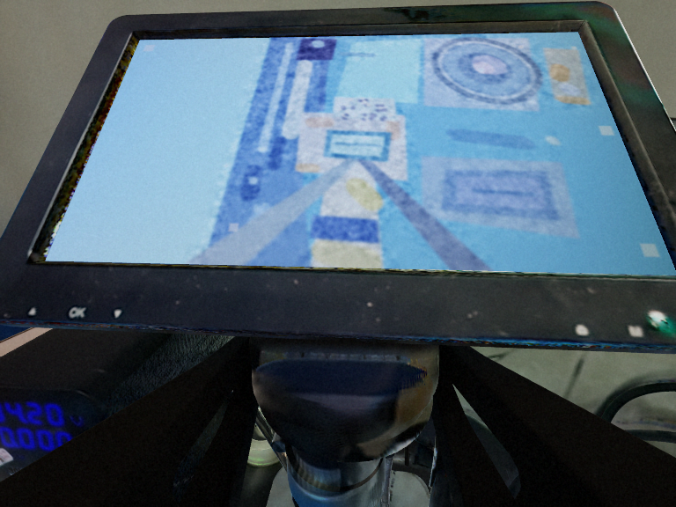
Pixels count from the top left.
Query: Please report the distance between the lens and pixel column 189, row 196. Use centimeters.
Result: Somewhere near 8.0cm.
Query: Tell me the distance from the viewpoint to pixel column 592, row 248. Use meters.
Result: Somewhere near 0.070m.
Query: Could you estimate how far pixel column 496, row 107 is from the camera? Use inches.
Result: I'd estimate 3.4in.
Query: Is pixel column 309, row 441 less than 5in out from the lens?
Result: yes
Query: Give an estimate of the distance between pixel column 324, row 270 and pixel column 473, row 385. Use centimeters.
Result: approx 4.5cm
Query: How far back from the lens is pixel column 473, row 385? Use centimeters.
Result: Looks like 7.0cm.
